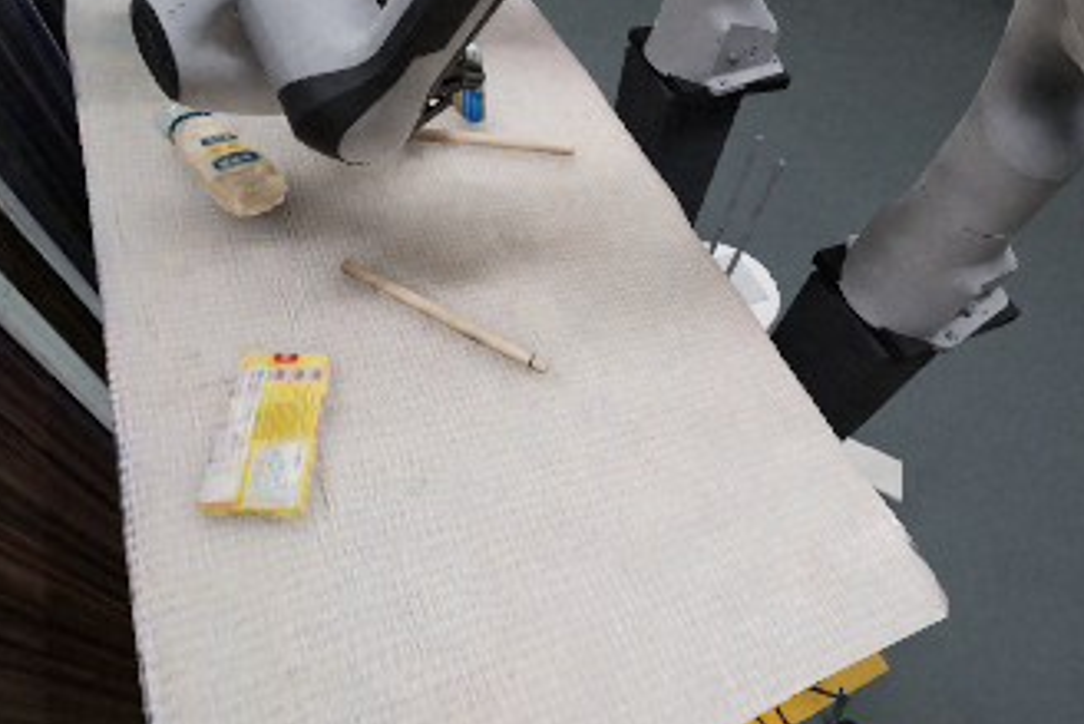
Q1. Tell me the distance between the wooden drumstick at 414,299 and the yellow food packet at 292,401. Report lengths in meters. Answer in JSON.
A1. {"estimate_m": 0.153}

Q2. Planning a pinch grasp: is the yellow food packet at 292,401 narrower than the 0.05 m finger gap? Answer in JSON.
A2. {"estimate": false}

